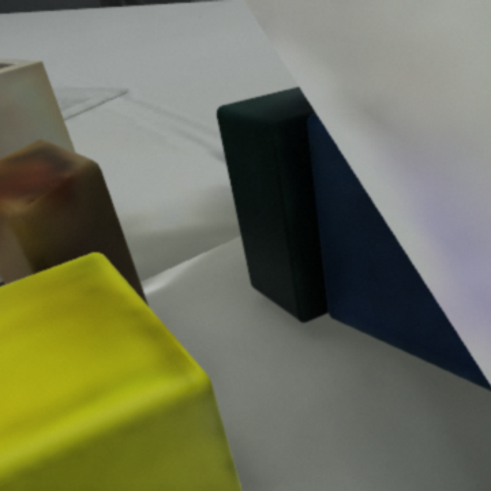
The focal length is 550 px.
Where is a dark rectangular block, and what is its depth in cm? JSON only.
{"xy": [254, 128], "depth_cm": 11.7}
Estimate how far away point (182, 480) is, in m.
0.069
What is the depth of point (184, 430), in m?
0.066
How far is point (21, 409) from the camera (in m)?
0.063
